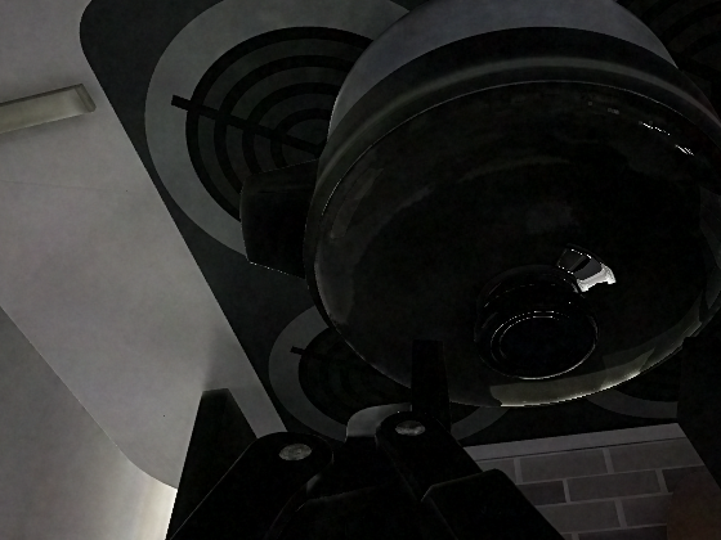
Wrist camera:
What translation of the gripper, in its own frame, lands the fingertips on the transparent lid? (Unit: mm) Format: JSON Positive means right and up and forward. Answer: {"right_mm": 3, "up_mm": 30, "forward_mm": 20}
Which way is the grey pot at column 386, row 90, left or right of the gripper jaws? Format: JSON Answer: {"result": "left"}
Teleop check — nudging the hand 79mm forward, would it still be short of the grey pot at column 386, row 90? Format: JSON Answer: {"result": false}
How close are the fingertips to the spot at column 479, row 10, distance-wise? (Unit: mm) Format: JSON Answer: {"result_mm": 97}
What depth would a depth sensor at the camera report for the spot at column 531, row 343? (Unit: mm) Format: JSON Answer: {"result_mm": 189}
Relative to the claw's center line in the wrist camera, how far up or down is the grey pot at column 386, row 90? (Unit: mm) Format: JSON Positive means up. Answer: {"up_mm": 60}
